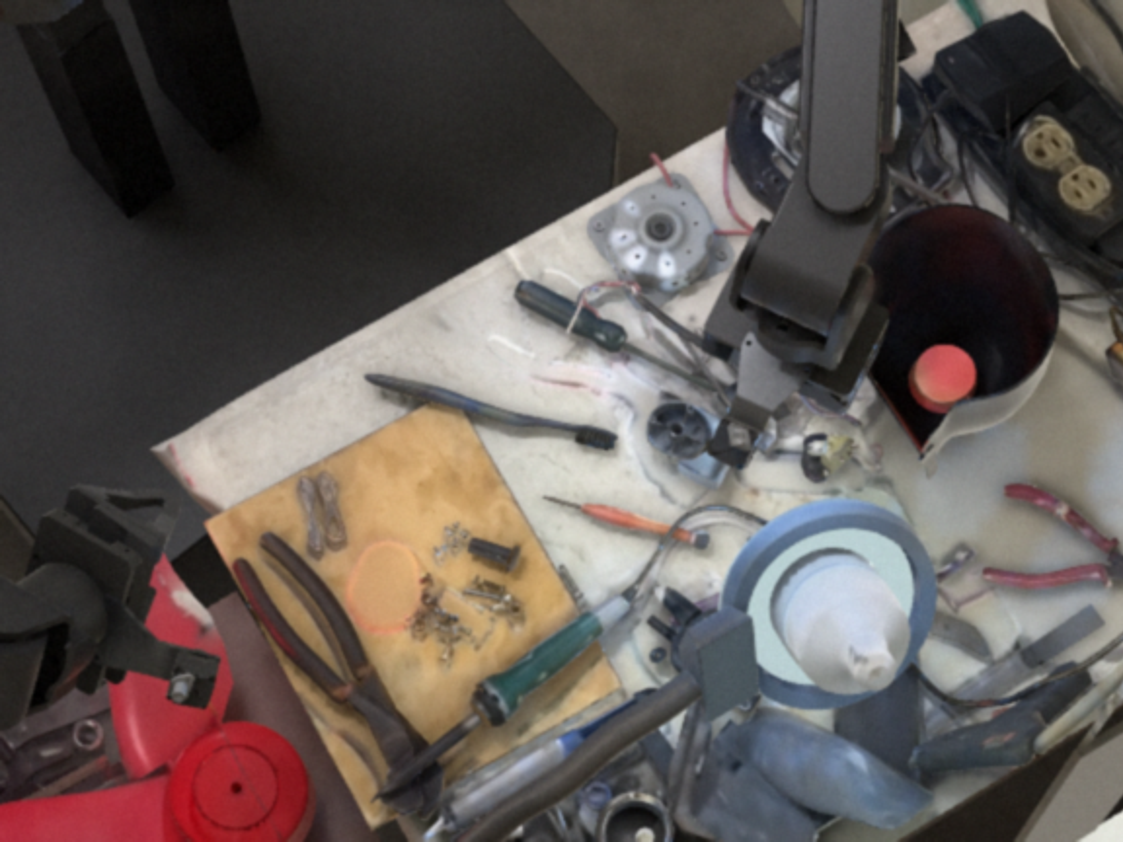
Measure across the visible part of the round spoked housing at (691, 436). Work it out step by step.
Physical size ≈ 4.4 cm
Edges: (678, 464), (706, 409)
Size in pixels = √((706 - 678)² + (464 - 409)²) = 62 px
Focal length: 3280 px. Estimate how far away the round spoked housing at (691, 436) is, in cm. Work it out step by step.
Distance from the camera = focal length · physical size / size in pixels = 3280 · 4.4 / 62 = 232.8 cm
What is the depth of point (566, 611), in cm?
224.2
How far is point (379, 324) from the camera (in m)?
2.309
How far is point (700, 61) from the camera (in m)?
3.113
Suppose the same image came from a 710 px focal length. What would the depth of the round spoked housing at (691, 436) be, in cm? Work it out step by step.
Distance from the camera = focal length · physical size / size in pixels = 710 · 4.4 / 62 = 50.4 cm
